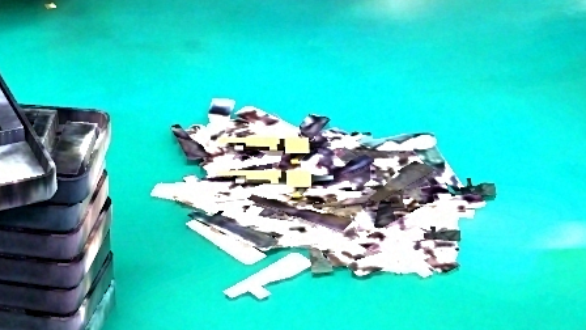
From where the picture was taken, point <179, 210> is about 47 inches away.
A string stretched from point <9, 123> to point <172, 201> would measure 6 inches.
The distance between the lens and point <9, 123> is 42 inches.
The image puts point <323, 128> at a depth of 49 inches.
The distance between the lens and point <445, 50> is 52 inches.
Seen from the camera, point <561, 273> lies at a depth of 45 inches.
